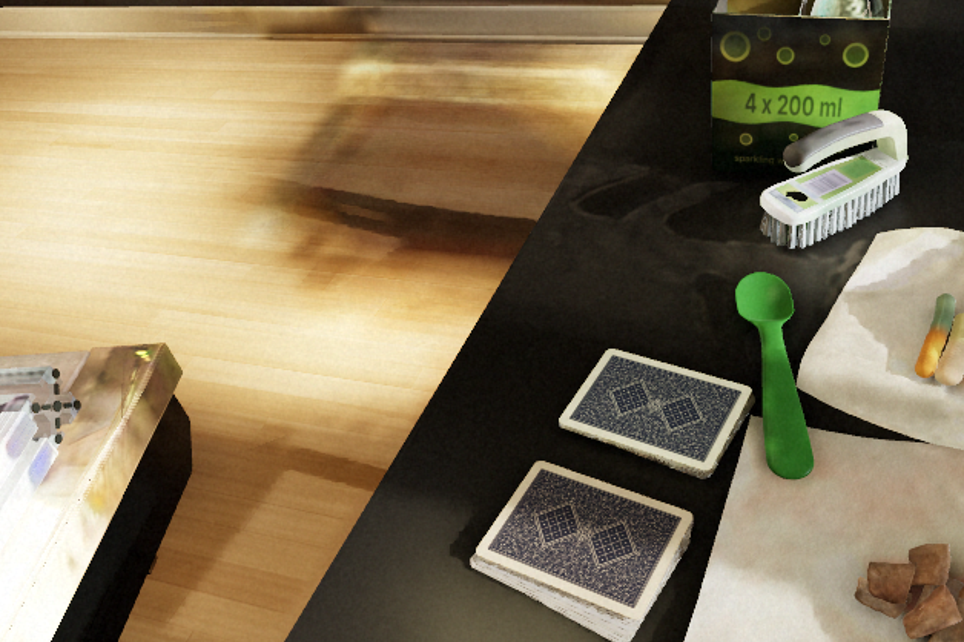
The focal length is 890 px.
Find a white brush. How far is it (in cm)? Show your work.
Pixel: (817, 205)
Endpoints: (764, 213), (906, 142)
Size in pixels = √((906 - 764)² + (213 - 142)²) = 159 px
Actual size ≈ 10.4 cm
Distance from the camera = focal length · actual size / size in pixels = 890 · 10.4 / 159 = 58.2 cm
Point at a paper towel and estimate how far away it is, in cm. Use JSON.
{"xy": [743, 638], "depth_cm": 38.4}
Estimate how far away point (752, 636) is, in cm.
38.5
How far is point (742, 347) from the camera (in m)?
0.517
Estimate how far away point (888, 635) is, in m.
0.380
